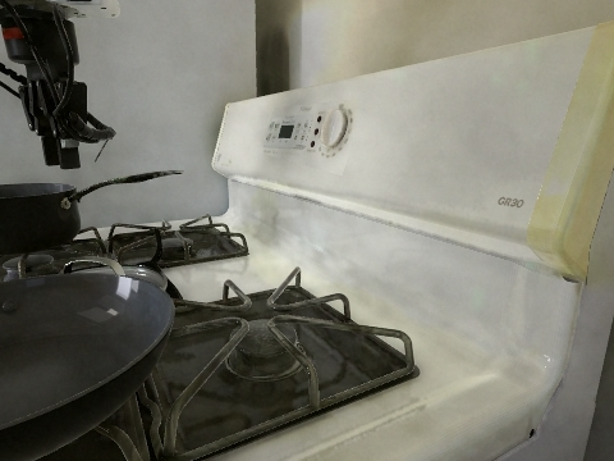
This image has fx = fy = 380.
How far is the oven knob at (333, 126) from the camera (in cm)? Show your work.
Real span ≈ 4.9 cm
Opposite edges: (327, 147), (339, 110)
Apparent span = √((339 − 327)² + (147 − 110)²) = 39 px
Depth = focal length × real span ÷ apparent span = 380 × 4.9 ÷ 39 = 47.7 cm
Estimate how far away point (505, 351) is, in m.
0.334
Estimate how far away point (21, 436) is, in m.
0.170
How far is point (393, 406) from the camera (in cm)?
29.7
